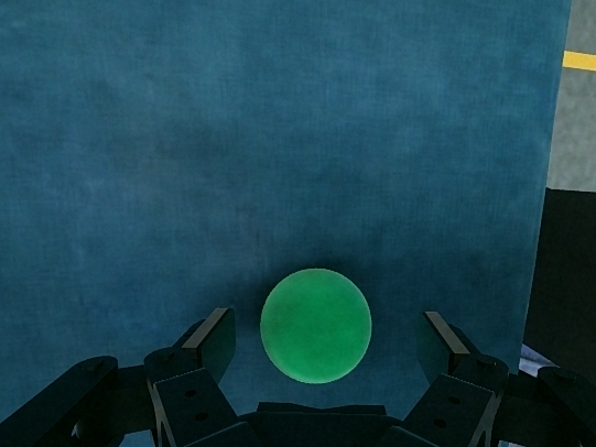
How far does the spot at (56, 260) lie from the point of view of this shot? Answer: 15.8 centimetres from the camera.
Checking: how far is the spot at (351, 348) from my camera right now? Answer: Estimated at 13.4 centimetres.
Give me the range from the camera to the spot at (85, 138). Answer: 15.2 centimetres, roughly.
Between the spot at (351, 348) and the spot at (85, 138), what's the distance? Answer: approx 14.4 centimetres
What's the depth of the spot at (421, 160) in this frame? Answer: Depth: 17.7 centimetres.
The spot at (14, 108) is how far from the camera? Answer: Somewhere near 14.7 centimetres.
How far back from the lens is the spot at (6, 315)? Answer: Its depth is about 15.9 centimetres.
